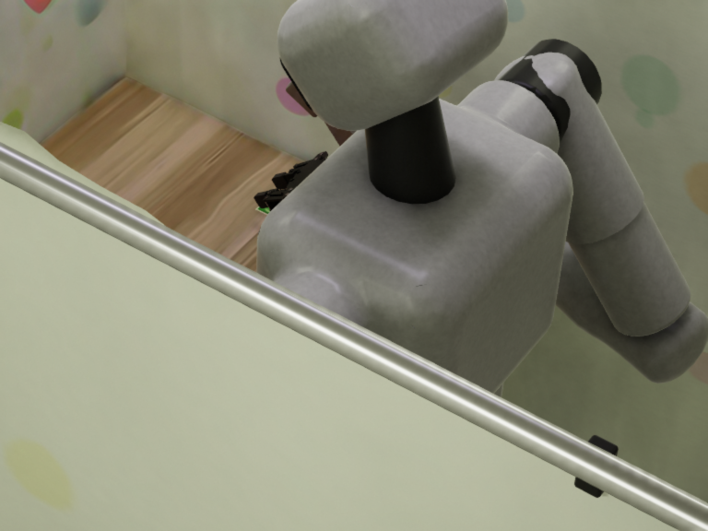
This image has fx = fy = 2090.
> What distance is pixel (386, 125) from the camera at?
172 centimeters or so.
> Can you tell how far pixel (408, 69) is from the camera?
Depth: 161 centimeters.
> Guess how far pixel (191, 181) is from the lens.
Looks like 252 centimeters.
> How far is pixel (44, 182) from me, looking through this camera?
Somewhere near 101 centimeters.
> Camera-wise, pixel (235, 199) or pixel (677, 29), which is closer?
Pixel (677, 29), by the look of it.
